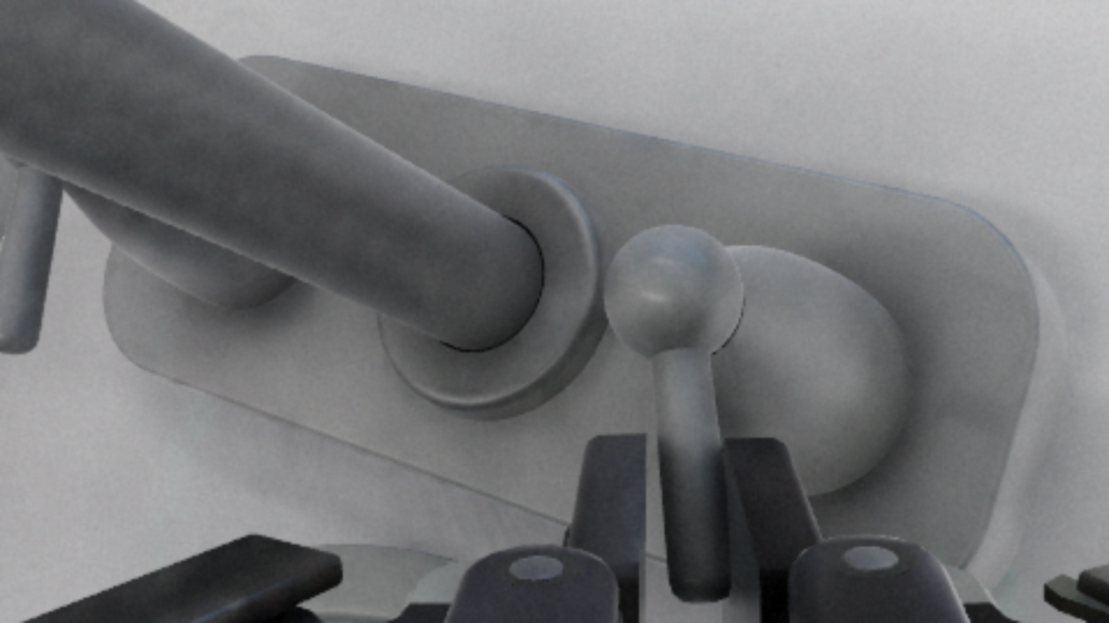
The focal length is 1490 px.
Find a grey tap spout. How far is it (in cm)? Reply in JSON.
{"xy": [461, 276], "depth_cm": 19.6}
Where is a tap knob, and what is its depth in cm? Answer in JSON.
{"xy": [832, 364], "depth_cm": 17.2}
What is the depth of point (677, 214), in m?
0.214
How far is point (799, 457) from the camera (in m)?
0.178
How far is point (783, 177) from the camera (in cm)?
20.9
